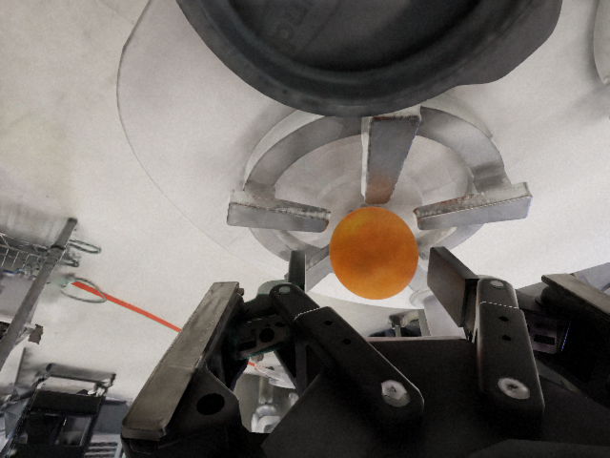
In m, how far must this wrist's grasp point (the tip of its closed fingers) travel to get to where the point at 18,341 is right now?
1.170

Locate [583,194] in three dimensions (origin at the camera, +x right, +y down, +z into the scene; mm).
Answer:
(150, -19, 178)

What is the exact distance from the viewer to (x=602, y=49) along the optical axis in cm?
11.1

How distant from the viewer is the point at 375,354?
0.081m

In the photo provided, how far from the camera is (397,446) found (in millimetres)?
65

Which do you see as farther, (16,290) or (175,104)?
(16,290)

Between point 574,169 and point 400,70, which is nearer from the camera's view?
point 400,70

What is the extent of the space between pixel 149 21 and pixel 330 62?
0.073 meters

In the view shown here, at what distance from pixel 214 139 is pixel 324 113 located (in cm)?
9.0

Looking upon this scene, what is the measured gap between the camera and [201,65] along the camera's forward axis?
4.77 inches

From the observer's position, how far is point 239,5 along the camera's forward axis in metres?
0.066

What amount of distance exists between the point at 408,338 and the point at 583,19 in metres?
0.119

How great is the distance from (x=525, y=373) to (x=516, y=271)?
0.203 meters

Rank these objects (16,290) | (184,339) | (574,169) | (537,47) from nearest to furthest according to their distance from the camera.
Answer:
1. (537,47)
2. (184,339)
3. (574,169)
4. (16,290)

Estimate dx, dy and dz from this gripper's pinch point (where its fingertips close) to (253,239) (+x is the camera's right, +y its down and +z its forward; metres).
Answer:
(-0.064, -0.010, 0.041)

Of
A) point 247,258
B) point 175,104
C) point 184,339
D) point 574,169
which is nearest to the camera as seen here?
point 184,339

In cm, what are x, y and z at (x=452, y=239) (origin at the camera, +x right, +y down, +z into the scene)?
(8.5, 0.6, 19.2)

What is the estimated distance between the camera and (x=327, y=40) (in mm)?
71

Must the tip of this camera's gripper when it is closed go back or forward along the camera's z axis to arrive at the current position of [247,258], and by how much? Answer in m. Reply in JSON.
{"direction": "forward", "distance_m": 0.059}

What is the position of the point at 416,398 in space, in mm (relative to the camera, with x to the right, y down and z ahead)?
(23, 35, 69)

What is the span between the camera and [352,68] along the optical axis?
76 mm

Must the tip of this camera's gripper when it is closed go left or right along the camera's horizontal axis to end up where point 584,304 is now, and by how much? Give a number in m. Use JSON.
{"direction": "right", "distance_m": 0.056}

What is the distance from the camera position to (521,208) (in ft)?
0.479

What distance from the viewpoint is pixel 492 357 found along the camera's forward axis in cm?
7.9

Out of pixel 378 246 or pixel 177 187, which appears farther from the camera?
pixel 177 187

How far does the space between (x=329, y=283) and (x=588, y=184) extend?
0.170 m

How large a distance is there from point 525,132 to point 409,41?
0.104 meters
